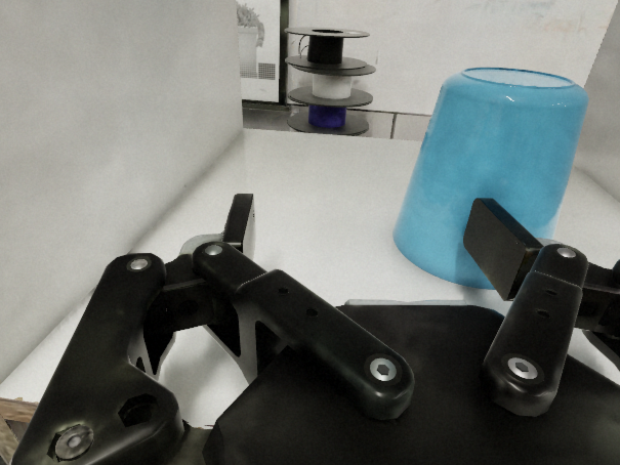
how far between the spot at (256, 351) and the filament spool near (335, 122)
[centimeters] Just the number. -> 91.4
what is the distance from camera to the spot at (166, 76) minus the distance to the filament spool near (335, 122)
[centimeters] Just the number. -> -73.8
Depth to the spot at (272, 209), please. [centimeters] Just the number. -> 23.7
